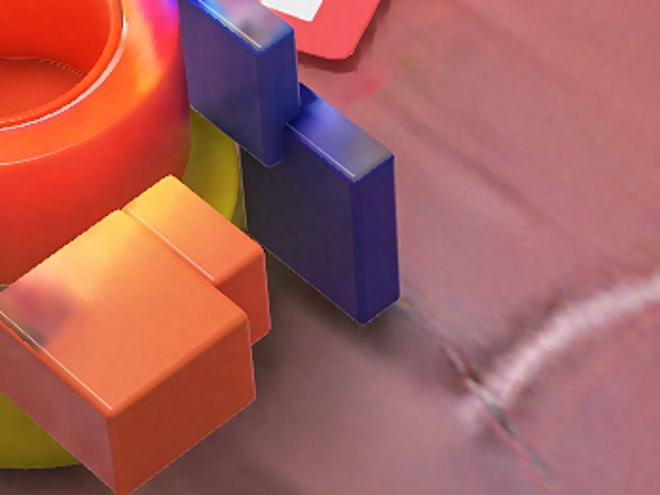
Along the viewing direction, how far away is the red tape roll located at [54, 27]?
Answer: 1.104 m
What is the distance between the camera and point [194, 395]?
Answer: 0.992 m
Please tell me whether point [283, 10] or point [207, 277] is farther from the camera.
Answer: Point [283, 10]
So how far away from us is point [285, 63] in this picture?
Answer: 1.064 m
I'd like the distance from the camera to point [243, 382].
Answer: 1.007 m
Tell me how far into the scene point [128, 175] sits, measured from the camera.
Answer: 1.052 m
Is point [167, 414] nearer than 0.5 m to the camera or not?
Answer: No
